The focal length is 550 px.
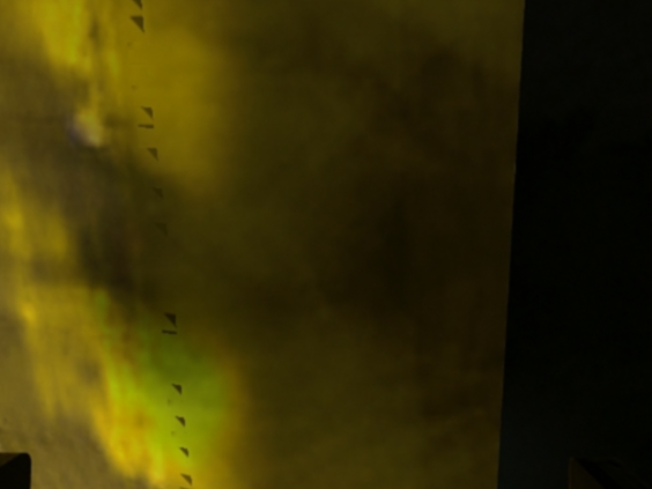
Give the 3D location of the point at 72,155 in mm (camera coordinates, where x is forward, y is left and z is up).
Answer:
(148, 65, 23)

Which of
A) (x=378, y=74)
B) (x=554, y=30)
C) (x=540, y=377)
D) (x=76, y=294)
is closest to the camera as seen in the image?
(x=378, y=74)

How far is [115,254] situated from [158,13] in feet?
0.209

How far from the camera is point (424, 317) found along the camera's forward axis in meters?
0.126

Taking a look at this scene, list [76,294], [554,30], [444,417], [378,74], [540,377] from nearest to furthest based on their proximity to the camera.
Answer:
[378,74], [444,417], [76,294], [554,30], [540,377]

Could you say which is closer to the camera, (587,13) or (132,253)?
(132,253)

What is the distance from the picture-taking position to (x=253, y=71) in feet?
0.399

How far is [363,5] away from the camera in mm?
109

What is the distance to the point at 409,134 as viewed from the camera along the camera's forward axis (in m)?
0.114

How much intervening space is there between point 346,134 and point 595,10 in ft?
0.394

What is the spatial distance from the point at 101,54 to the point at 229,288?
0.065 m

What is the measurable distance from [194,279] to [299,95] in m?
0.057

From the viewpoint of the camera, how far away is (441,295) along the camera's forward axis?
12.4cm

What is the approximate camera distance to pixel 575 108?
190 millimetres

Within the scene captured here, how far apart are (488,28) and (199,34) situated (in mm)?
64

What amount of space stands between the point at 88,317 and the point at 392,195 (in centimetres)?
9.6

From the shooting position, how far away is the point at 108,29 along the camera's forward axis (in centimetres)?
13.3

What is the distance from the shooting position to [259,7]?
0.384 ft

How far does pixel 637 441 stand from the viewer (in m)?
0.218

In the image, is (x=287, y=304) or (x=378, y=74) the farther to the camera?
(x=287, y=304)

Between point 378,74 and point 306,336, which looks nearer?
point 378,74

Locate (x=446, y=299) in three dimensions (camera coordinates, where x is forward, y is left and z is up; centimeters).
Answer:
(12.3, -2.7, -1.2)

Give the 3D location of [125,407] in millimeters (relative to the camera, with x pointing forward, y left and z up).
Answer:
(167, 57, -46)
